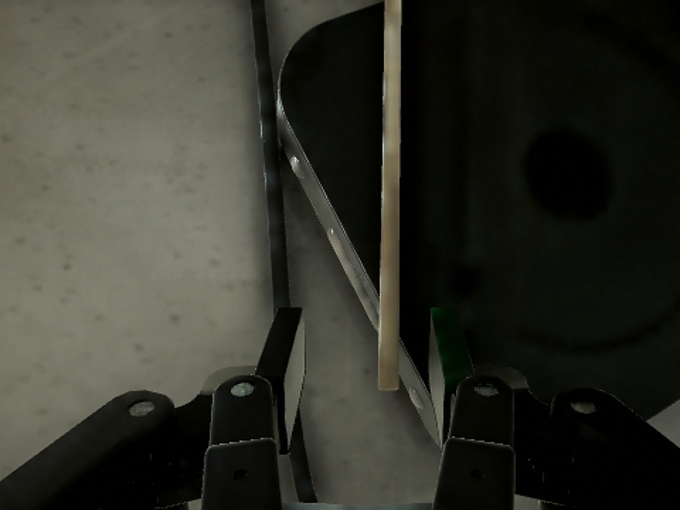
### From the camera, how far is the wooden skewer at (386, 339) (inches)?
About 7.1 inches.

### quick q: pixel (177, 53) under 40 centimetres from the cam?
Yes.

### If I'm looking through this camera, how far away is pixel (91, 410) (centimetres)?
About 20.6 centimetres.

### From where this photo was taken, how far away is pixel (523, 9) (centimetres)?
About 22.0 centimetres.

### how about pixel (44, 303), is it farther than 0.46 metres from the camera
No.

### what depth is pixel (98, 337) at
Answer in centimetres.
About 21.2 centimetres.

